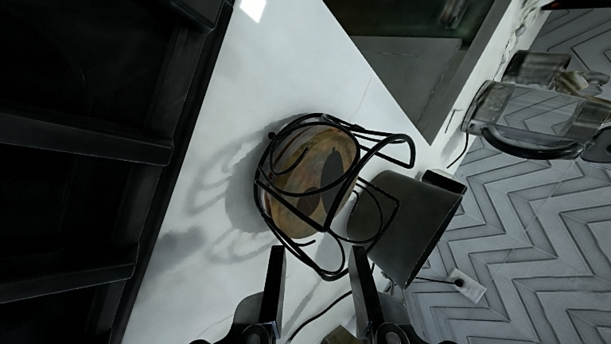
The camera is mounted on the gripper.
**What's the z-distance of the wire coaster basket at pixel 349,173 from the camera?
A: 0.11 m
B: 0.17 m**
A

**how far do I still have to push forward to be even with the spot at pixel 287,101
A: 0.09 m
B: 0.06 m**
A

**Is the spot at pixel 91,49 or the spot at pixel 174,271 nearer my end effector?
A: the spot at pixel 91,49
B: the spot at pixel 174,271**
B

**Tell me whether the wire coaster basket at pixel 349,173 sits left of the fingers.
A: Yes
B: No**
B

**From the jaws, how far left or right is the spot at pixel 287,101?
A: 0.02 m right
B: 0.02 m left**
B

